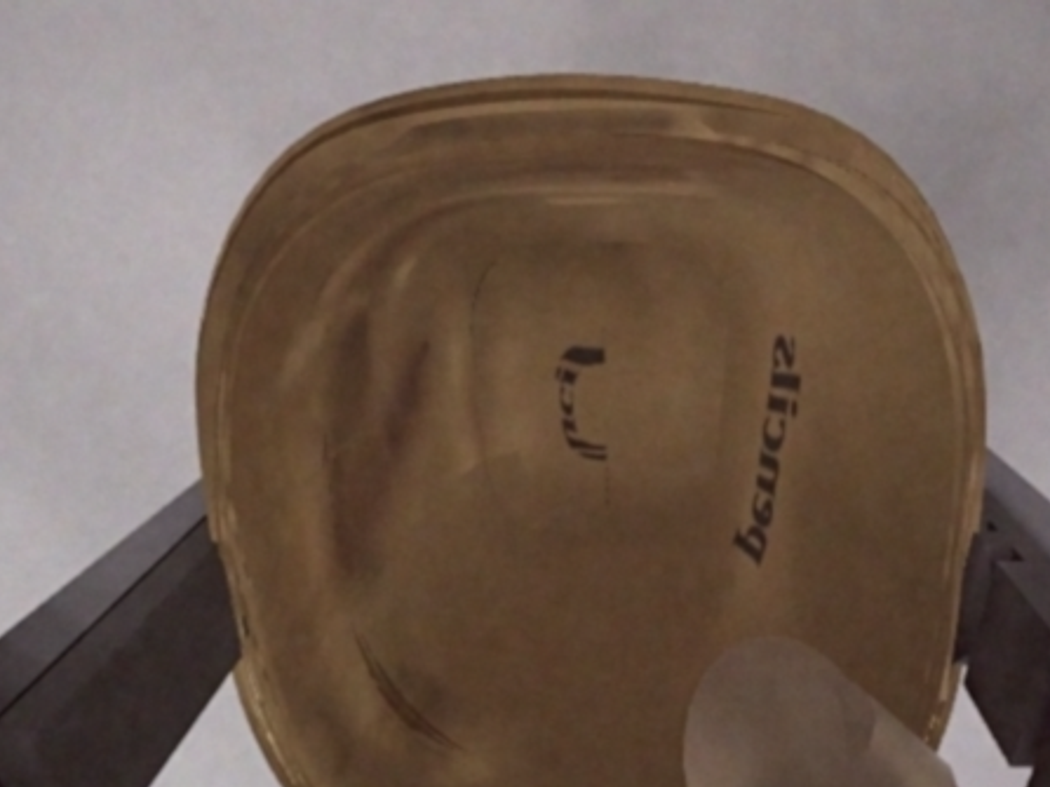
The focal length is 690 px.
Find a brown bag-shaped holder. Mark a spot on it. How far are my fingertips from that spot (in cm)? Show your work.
Where the fingertips would meet: at (603, 466), depth ≈ 7.9 cm
Brown bag-shaped holder: at (689, 318), depth ≈ 11.8 cm
Ahead = object depth - fingertip depth = 11.8 - 7.9 = 3.9 cm
Right of the fingertips ≈ 1.5 cm
Down from the fingertips ≈ -2.5 cm
Distance = √(ahead² + right² + down²) = √(3.9² + 1.5² + (-2.5)²) = 4.9 cm
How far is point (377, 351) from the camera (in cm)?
8.6
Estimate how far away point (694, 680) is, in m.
0.097
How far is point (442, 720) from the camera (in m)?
0.089
